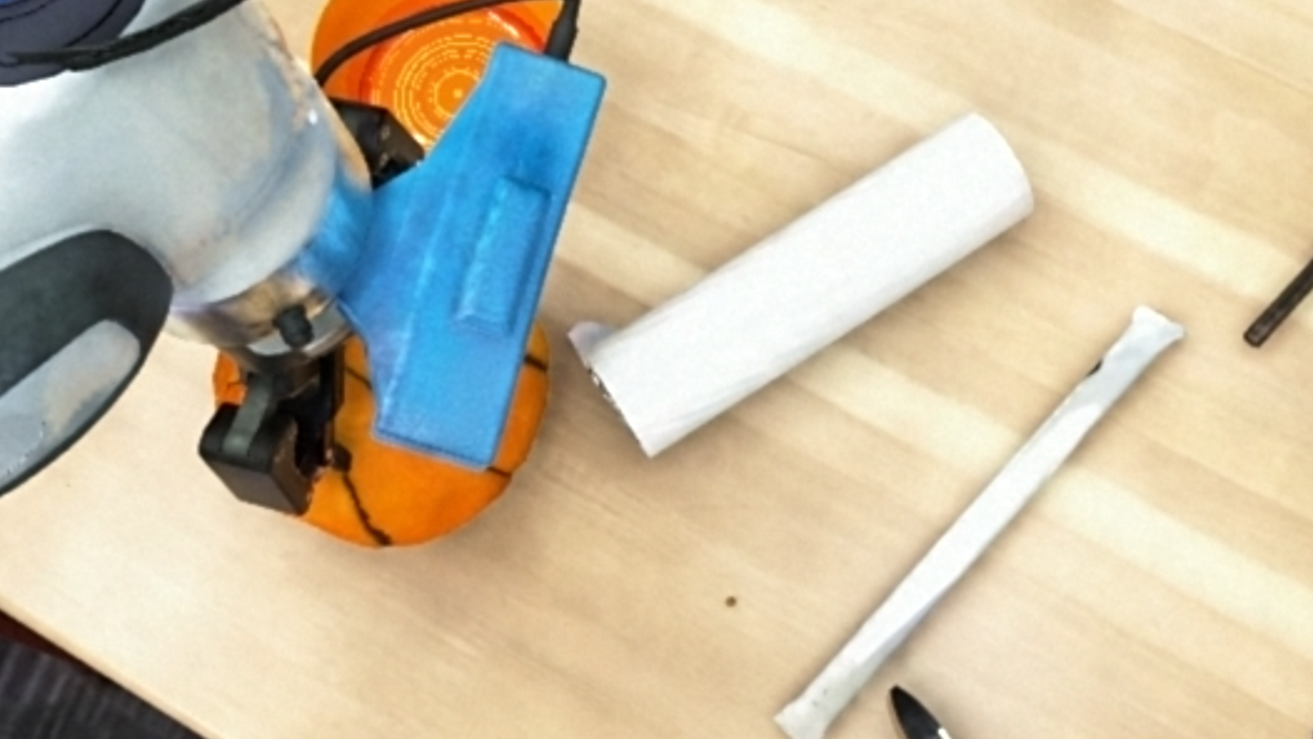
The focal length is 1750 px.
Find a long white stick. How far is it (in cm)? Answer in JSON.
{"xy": [1092, 398], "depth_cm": 76.3}
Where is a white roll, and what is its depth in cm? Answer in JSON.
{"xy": [697, 325], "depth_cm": 74.1}
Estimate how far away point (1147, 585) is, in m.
0.75
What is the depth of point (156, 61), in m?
0.40
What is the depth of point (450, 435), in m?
0.54
